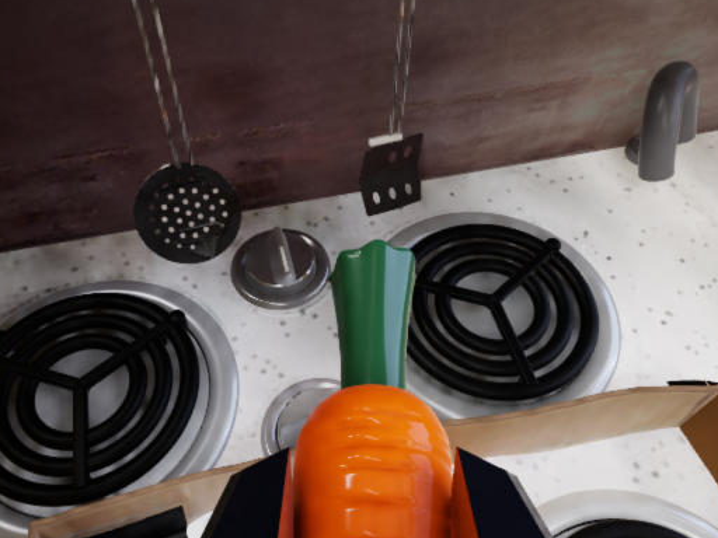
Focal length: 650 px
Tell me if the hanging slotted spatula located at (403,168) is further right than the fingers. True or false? true
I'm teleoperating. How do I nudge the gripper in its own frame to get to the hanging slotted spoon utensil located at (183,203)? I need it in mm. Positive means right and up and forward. [-81, -26, 201]
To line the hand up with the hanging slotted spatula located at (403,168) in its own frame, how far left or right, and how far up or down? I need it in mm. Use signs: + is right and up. [23, -18]
